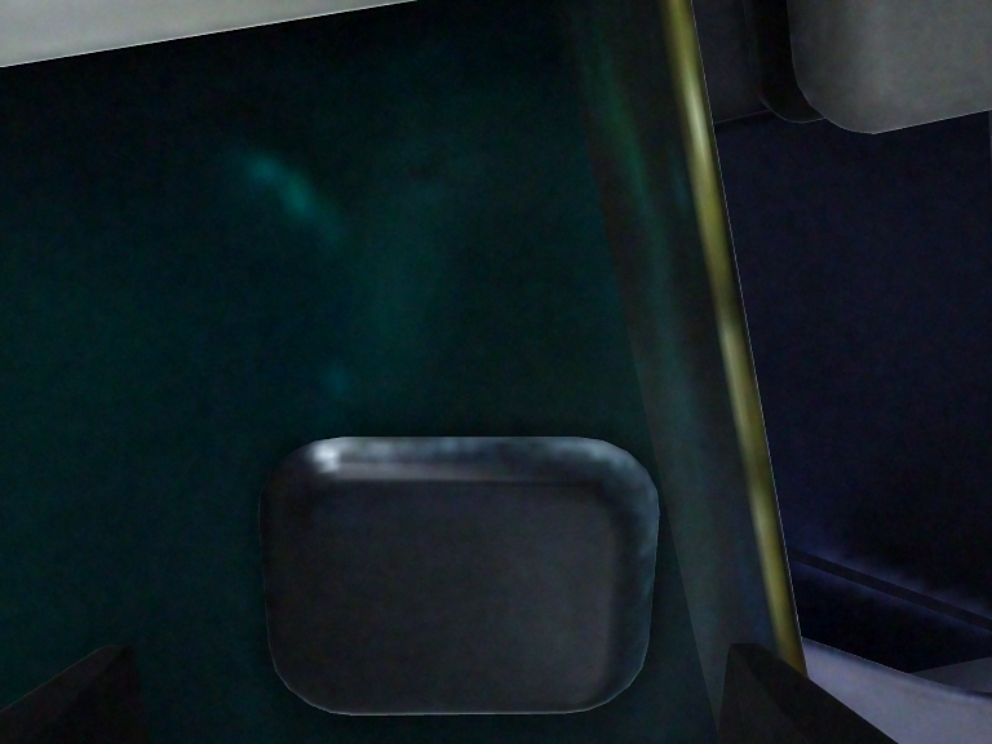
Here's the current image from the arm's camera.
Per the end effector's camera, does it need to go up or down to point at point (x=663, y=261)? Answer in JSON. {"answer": "up"}
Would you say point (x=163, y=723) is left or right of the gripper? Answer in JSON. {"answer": "left"}
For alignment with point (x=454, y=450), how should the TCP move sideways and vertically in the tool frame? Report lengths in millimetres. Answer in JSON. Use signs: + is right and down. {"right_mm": 2, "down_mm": -15}
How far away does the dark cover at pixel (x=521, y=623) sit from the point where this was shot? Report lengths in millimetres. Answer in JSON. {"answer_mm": 138}
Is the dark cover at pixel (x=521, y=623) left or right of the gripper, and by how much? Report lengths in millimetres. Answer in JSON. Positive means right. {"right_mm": 9}
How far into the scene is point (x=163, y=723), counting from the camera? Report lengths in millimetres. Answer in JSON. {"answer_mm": 149}
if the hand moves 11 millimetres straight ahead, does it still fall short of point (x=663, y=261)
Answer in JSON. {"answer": true}
